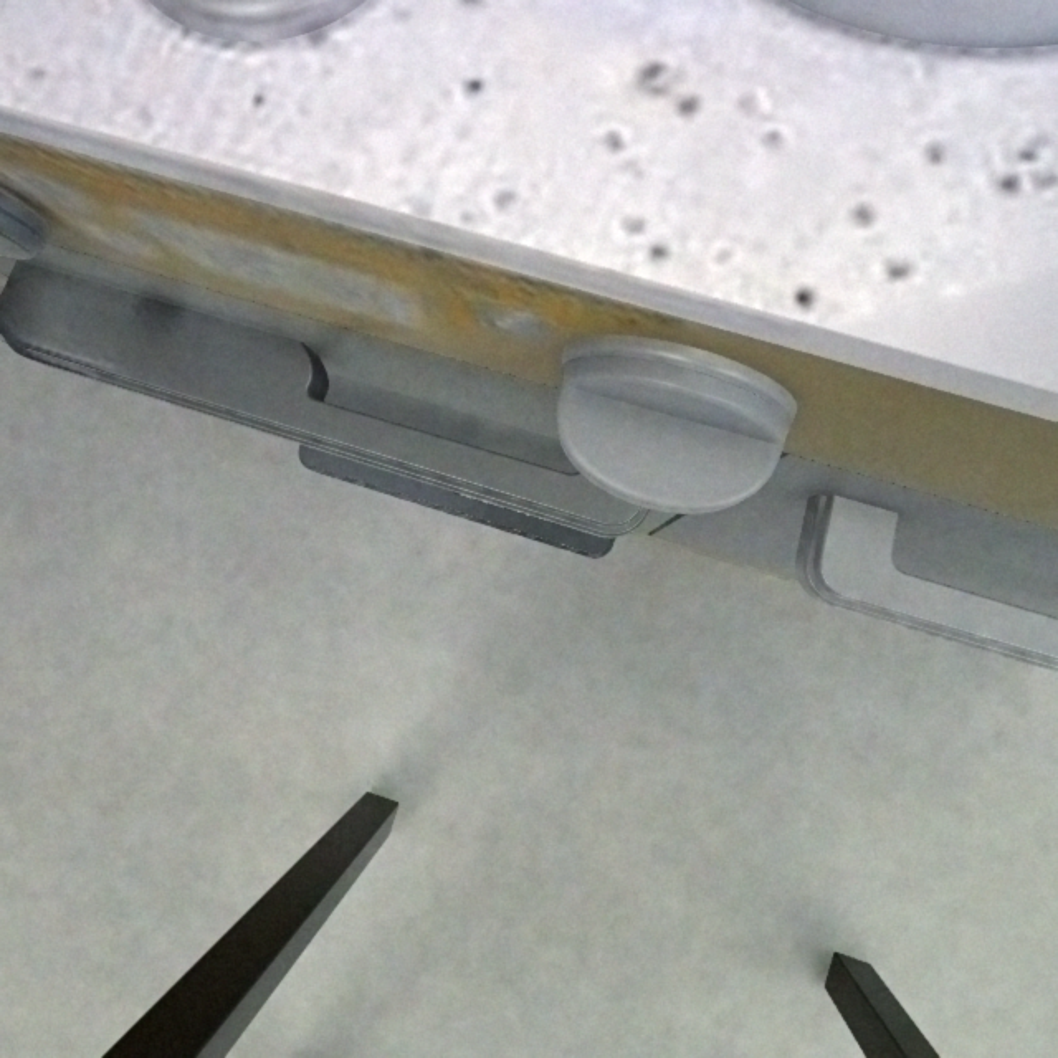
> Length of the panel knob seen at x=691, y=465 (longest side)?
0.050m
